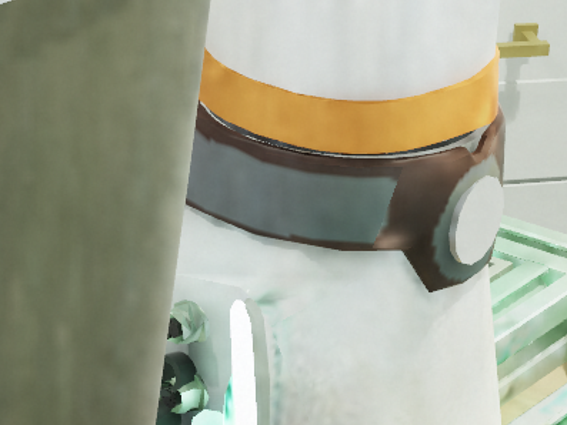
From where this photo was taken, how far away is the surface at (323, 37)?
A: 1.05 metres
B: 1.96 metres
A
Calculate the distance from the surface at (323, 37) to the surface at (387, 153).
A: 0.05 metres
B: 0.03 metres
A
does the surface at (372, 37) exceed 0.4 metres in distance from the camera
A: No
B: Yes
B
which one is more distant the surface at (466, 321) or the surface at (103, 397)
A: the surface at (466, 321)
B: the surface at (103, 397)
A
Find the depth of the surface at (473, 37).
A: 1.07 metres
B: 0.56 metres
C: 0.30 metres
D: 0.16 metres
A
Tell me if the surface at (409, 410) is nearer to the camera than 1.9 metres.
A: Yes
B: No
A
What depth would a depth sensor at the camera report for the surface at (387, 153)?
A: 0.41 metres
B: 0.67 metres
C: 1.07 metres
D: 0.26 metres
C
